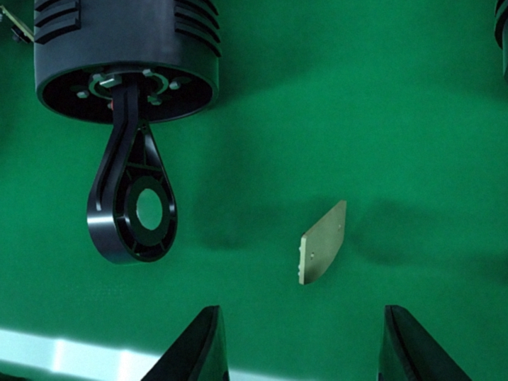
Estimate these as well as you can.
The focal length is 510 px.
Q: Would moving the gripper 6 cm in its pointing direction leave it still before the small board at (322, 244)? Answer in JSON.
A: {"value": false}
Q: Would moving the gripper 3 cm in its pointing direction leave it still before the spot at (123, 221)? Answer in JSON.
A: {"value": true}
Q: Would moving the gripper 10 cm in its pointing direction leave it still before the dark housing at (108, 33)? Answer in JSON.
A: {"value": false}
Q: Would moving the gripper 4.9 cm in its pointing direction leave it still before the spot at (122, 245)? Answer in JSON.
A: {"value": false}
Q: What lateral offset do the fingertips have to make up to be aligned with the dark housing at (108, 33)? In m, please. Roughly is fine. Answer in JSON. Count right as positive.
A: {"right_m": -0.05}
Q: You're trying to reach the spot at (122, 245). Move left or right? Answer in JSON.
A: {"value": "left"}
